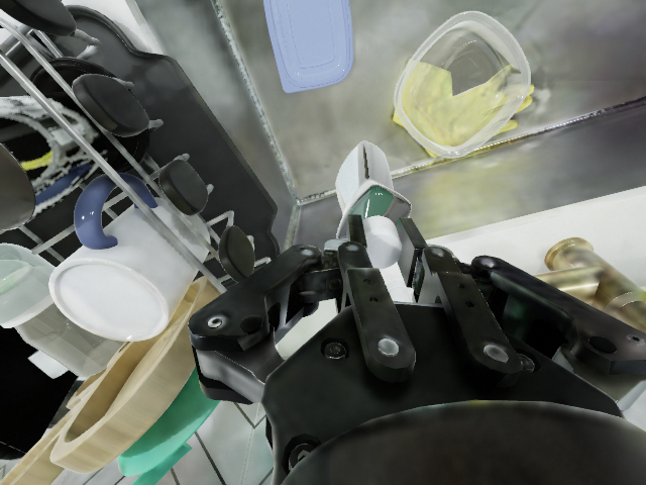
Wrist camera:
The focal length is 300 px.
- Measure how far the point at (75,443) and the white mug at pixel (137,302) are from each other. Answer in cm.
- Roughly 8.6 centimeters.
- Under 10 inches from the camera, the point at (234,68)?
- no
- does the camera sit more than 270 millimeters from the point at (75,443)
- no
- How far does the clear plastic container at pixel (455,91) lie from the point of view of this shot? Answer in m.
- Estimated at 0.480 meters.
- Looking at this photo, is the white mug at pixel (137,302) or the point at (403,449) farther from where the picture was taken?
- That would be the white mug at pixel (137,302).
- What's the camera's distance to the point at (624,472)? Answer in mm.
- It's roughly 33 millimeters from the lens.
